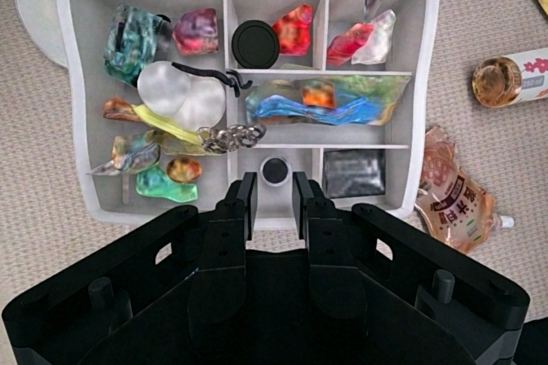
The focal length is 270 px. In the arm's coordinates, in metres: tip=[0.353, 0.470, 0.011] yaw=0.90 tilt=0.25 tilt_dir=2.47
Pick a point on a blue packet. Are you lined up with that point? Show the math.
Blue packet: pixel (336, 96)
Spot straight below the gripper: (274, 182)
Gap right in the picture ≈ 0.041 m
Gap up in the picture ≈ 0.058 m
Picture right, in the arm's axes = (cos(yaw), sin(yaw)) = (cos(0.90), sin(0.90)) = (0.622, 0.783)
Picture up, in the arm's axes = (-sin(yaw), cos(yaw)) = (-0.783, 0.622)
Move = gap right * picture right + gap up * picture up = 0.041 * (0.622, 0.783) + 0.058 * (-0.783, 0.622) = (-0.020, 0.068) m
New position = tip + move = (0.353, 0.470) + (-0.020, 0.068) = (0.333, 0.538) m
Distance to move = sqrt((-0.020)^2 + 0.068^2) = 0.071 m
Lined up (within 0.02 m)? 0.071 >= 0.02, so no
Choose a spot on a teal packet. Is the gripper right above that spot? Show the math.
Teal packet: pixel (139, 44)
Spot straight below the gripper: (274, 182)
Gap right in the picture ≈ -0.081 m
Gap up in the picture ≈ 0.086 m
Picture right, in the arm's axes = (cos(yaw), sin(yaw)) = (cos(0.90), sin(0.90)) = (0.622, 0.783)
Picture up, in the arm's axes = (-sin(yaw), cos(yaw)) = (-0.783, 0.622)
Move = gap right * picture right + gap up * picture up = -0.081 * (0.622, 0.783) + 0.086 * (-0.783, 0.622) = (-0.118, -0.010) m
New position = tip + move = (0.353, 0.470) + (-0.118, -0.010) = (0.235, 0.460) m
Distance to move = sqrt((-0.118)^2 + (-0.010)^2) = 0.118 m
Lined up (within 0.02 m)? 0.118 >= 0.02, so no
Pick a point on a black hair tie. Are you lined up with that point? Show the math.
Black hair tie: pixel (186, 69)
Spot straight below the gripper: (274, 182)
Gap right in the picture ≈ -0.047 m
Gap up in the picture ≈ 0.067 m
Picture right, in the arm's axes = (cos(yaw), sin(yaw)) = (cos(0.90), sin(0.90)) = (0.622, 0.783)
Picture up, in the arm's axes = (-sin(yaw), cos(yaw)) = (-0.783, 0.622)
Move = gap right * picture right + gap up * picture up = -0.047 * (0.622, 0.783) + 0.067 * (-0.783, 0.622) = (-0.082, 0.005) m
New position = tip + move = (0.353, 0.470) + (-0.082, 0.005) = (0.271, 0.475) m
Distance to move = sqrt((-0.082)^2 + 0.005^2) = 0.082 m
Lined up (within 0.02 m)? 0.082 >= 0.02, so no
